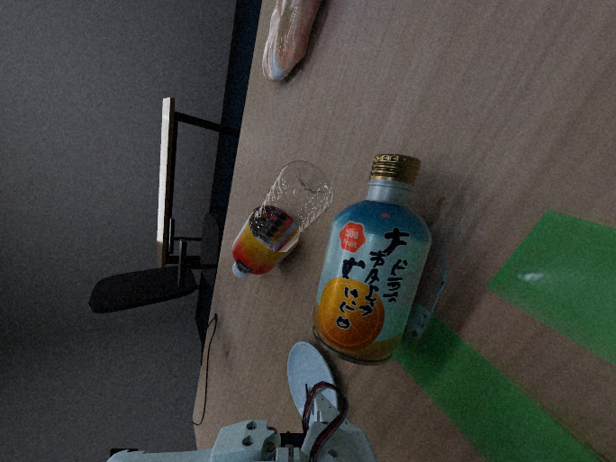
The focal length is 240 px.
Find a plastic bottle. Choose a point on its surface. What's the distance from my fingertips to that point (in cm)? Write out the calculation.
Where the fingertips would meet: at (287, 389), depth: about 19.4 cm
Plastic bottle: at (269, 222), depth: about 24.5 cm
Forward = object depth - fingertip depth = 24.5 - 19.4 = 5.1 cm
Right of the fingertips: about -1.9 cm
Down from the fingertips: about -14.2 cm
Straight-line distance = sqrt(forward^2 + right^2 + down^2) = sqrt(5.1^2 + (-1.9)^2 + (-14.2)^2) = 15.2 cm
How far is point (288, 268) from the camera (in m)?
0.323
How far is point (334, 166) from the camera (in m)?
0.248
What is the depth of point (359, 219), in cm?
14.0
